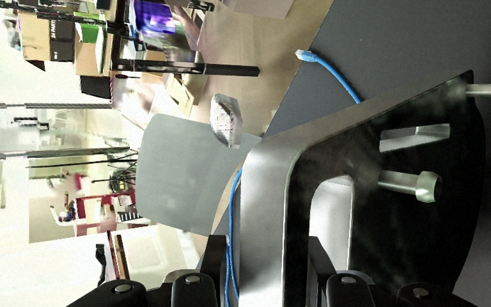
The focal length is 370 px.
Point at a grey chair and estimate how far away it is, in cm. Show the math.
Position in the image: (199, 170)
Edges: (143, 133), (229, 179)
Apparent size = √((229 - 143)² + (179 - 133)²) = 98 px
Actual size ≈ 30.2 cm
Depth = focal length · actual size / apparent size = 370 · 30.2 / 98 = 114.0 cm
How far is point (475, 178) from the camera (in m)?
0.30
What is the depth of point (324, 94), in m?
0.49
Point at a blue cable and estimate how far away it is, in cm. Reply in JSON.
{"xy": [231, 259], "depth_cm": 75.8}
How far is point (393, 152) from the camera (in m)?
0.17
